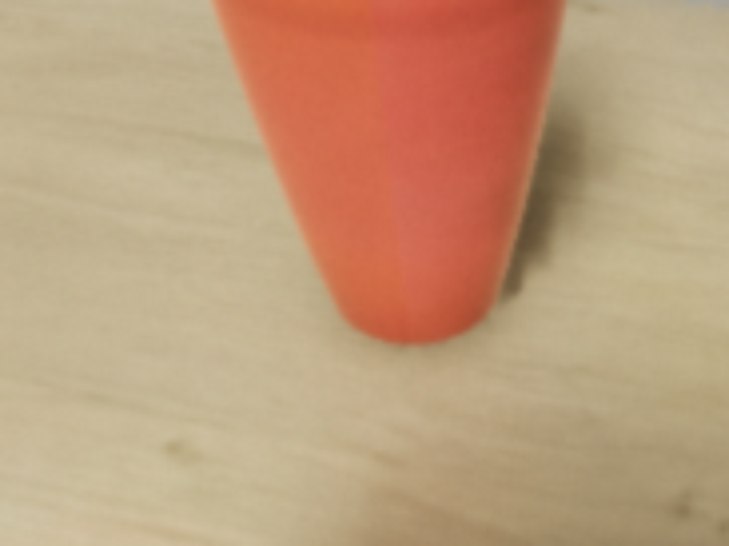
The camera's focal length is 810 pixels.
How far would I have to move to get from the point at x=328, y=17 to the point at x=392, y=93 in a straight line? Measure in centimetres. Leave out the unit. 1.8
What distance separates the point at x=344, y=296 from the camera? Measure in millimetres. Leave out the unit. 216
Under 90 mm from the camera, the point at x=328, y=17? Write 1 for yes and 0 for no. 0
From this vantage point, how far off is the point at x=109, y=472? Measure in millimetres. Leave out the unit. 208
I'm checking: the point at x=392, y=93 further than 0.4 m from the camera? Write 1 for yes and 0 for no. 0
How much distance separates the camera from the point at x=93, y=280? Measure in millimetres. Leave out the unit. 258
